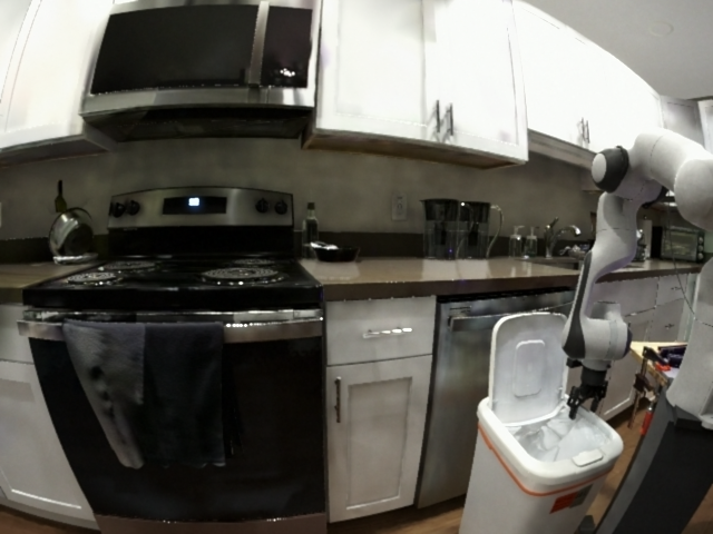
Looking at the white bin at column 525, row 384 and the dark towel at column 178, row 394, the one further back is the white bin.
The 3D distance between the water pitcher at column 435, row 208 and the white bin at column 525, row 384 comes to 79 cm.
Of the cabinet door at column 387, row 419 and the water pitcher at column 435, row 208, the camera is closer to the cabinet door.
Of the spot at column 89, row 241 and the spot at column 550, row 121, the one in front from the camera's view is the spot at column 89, row 241.
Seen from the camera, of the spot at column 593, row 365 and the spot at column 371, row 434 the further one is the spot at column 371, row 434.
